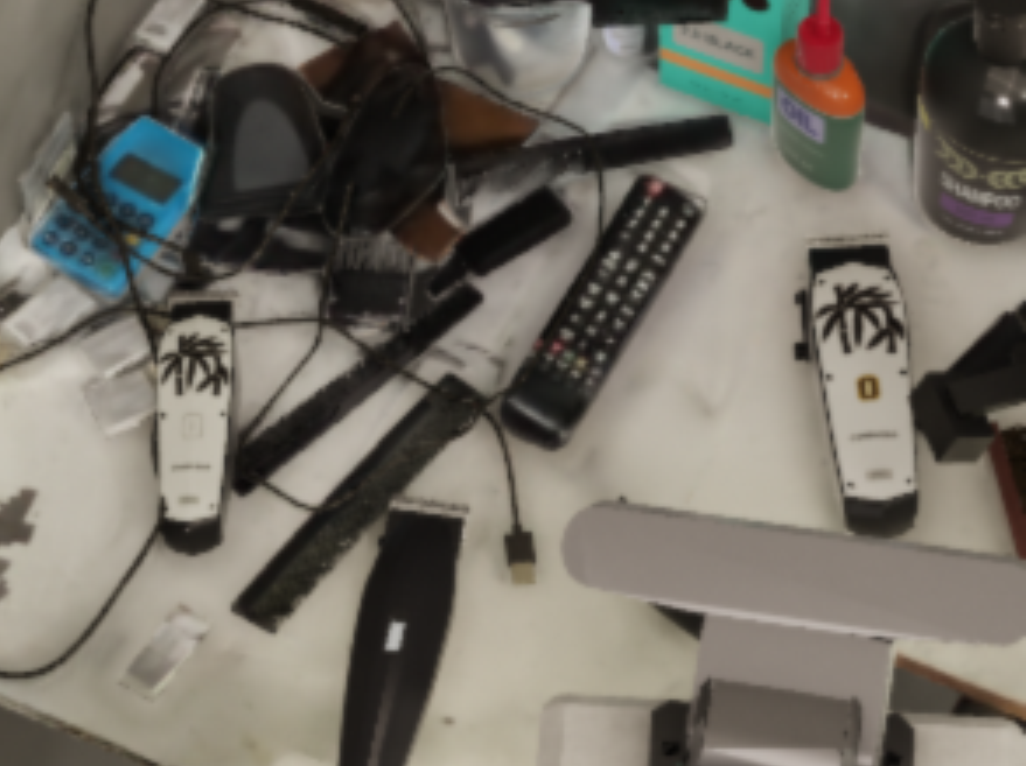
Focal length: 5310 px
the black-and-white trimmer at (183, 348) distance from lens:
2.9 meters.
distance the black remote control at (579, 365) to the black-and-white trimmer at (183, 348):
0.2 meters.
